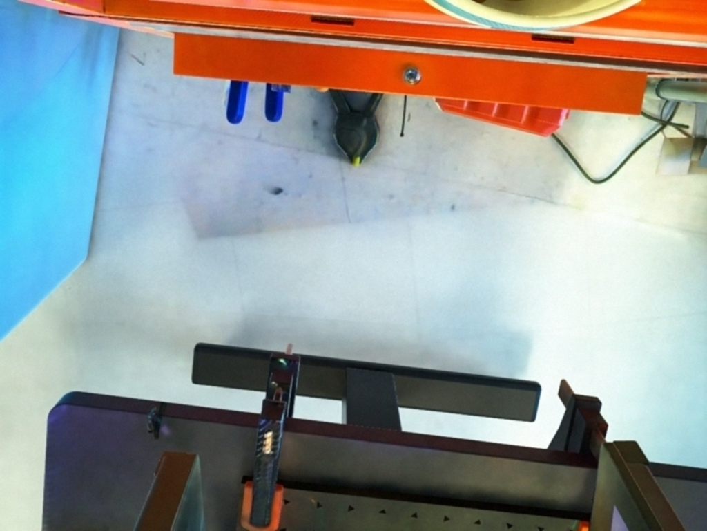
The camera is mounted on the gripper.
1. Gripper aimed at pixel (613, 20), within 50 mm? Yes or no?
no
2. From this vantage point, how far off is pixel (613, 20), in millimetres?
It's about 308 mm away.
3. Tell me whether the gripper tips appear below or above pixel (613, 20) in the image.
The gripper tips appear below pixel (613, 20) in the image.
